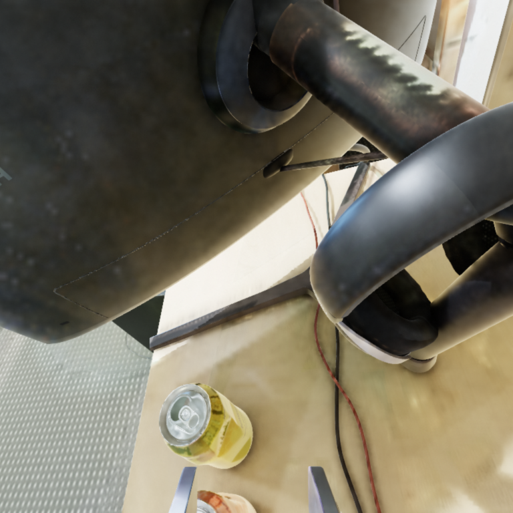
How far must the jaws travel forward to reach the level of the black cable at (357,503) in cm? about 15.9 cm
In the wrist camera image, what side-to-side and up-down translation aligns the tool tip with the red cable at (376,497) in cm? right 12.3 cm, down 11.9 cm
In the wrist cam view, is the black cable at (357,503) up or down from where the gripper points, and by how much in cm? down 12.5 cm
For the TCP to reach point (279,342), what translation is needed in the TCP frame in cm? right 4.2 cm, up 0.1 cm, forward 28.7 cm
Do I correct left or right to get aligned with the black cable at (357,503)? right
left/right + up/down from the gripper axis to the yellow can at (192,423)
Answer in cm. left 5.4 cm, down 4.0 cm
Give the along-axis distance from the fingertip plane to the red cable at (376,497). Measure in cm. about 15.9 cm
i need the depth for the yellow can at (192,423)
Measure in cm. about 29.3 cm
